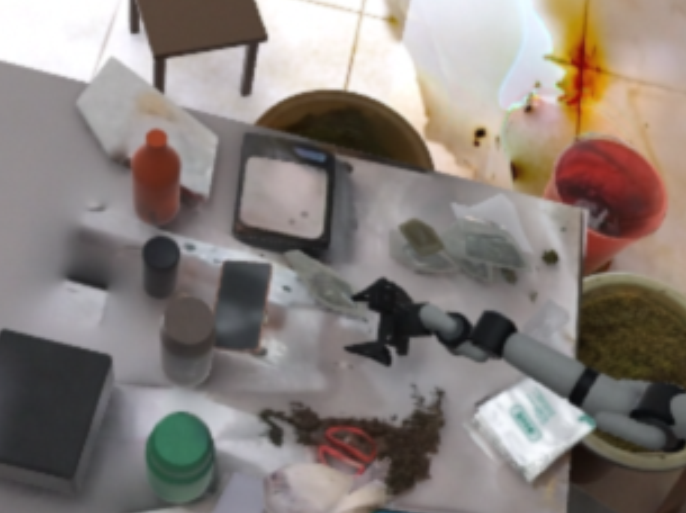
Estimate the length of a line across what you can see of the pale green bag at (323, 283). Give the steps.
Actual span ≈ 16.1 cm
Edge pixels: (288, 260), (364, 311)
Span in the image = √((364 - 288)² + (311 - 260)²) = 92 px
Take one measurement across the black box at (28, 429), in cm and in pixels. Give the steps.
Actual span ≈ 21.4 cm
Edge pixels: (13, 478), (58, 342)
Span in the image = √((58 - 13)² + (478 - 342)²) = 143 px
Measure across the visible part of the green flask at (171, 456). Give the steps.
Actual span ≈ 9.9 cm
Edge pixels: (146, 456), (213, 456)
Span in the image = 213 - 146 = 67 px
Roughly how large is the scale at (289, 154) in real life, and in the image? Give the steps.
Actual span ≈ 17.5 cm
Edge pixels: (236, 185), (332, 197)
Span in the image = √((332 - 236)² + (197 - 185)²) = 97 px
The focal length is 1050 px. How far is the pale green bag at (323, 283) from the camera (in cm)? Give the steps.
Depth = focal length × actual span / span in the image = 1050 × 16.1 / 92 = 183.8 cm
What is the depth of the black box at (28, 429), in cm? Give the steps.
Depth = focal length × actual span / span in the image = 1050 × 21.4 / 143 = 157.1 cm
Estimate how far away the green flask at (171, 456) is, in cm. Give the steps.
Depth = focal length × actual span / span in the image = 1050 × 9.9 / 67 = 155.1 cm
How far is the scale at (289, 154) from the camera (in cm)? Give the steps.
Depth = focal length × actual span / span in the image = 1050 × 17.5 / 97 = 189.4 cm
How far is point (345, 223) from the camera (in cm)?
193.8
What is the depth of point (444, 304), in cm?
189.3
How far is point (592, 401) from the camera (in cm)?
157.4
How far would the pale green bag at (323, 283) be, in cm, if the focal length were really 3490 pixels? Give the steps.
Depth = focal length × actual span / span in the image = 3490 × 16.1 / 92 = 610.8 cm
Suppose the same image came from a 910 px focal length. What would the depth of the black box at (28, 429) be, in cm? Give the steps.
Depth = focal length × actual span / span in the image = 910 × 21.4 / 143 = 136.2 cm
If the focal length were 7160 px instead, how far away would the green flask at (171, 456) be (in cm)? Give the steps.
Depth = focal length × actual span / span in the image = 7160 × 9.9 / 67 = 1058.0 cm
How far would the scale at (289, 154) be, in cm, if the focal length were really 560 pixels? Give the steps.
Depth = focal length × actual span / span in the image = 560 × 17.5 / 97 = 101.0 cm
